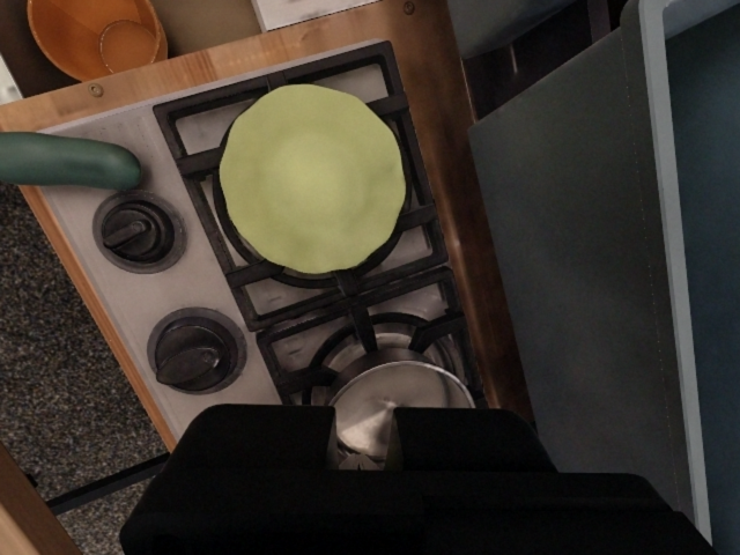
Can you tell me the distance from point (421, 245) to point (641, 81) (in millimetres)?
168

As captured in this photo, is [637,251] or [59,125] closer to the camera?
[637,251]

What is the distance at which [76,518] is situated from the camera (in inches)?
30.86

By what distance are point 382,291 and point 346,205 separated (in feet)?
0.205

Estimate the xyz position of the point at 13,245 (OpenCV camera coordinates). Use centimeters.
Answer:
(-68.5, -6.1, 65.7)

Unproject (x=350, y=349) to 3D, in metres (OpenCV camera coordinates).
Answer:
(-0.013, 0.049, 0.233)

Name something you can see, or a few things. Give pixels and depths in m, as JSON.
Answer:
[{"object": "yellow-green plate", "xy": [280, 165], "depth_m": 0.183}, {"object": "knob", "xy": [140, 238], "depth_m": 0.188}, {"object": "green cucumber", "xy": [73, 154], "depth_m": 0.168}]

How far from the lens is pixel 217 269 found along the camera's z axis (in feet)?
0.694

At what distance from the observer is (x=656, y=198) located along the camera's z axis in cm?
7.2

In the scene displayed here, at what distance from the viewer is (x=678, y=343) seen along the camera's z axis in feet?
0.261

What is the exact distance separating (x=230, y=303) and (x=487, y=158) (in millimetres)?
171

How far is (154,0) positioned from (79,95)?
0.138 metres

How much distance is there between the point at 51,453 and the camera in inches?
29.36

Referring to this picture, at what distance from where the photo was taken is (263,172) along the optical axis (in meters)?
0.181

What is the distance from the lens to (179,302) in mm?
211

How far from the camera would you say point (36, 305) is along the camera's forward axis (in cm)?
68.4

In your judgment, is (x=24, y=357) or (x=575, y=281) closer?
(x=575, y=281)

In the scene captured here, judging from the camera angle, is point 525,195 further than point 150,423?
No
